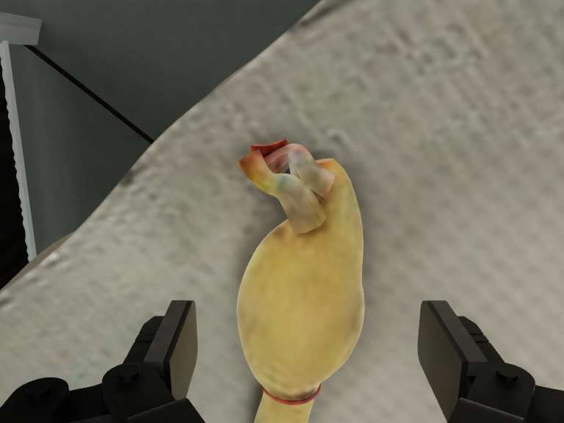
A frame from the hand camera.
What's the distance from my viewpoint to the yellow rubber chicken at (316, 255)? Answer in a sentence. Along the camera's viewing axis, the yellow rubber chicken at (316, 255) is 6.4 in out.
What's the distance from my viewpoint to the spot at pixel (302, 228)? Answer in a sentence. Along the camera's viewing axis, the spot at pixel (302, 228) is 6.3 in out.
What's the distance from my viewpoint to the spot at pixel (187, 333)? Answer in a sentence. Along the camera's viewing axis, the spot at pixel (187, 333) is 5.9 in out.
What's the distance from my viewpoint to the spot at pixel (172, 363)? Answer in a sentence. Along the camera's viewing axis, the spot at pixel (172, 363) is 5.1 in out.
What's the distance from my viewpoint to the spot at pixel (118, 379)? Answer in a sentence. Along the camera's viewing axis, the spot at pixel (118, 379) is 4.6 in out.
